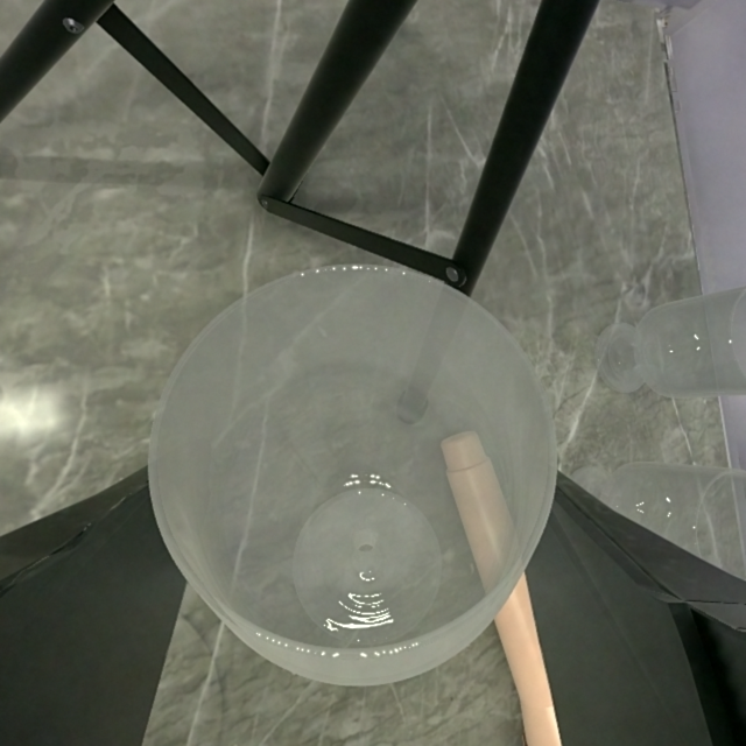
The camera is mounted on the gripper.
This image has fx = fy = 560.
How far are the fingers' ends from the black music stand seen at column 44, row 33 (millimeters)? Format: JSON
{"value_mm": 172}
